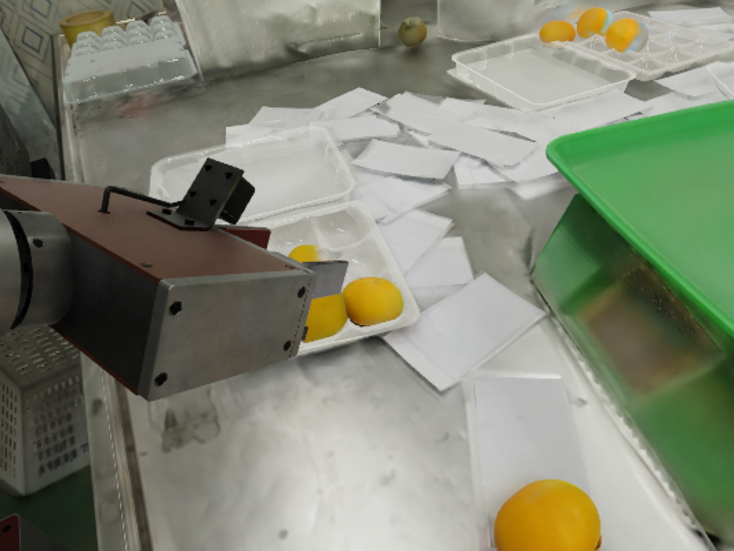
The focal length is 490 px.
> From the camera, how far is the white paper at x=459, y=106 (centimetres)? No need to be exact.
67
> From the camera, how far is the persimmon at x=383, y=296 (centimetres)? No need to be exact.
38
> From the camera, how far is the spot at pixel x=208, y=230 (centimetres)? No need to be exact.
24
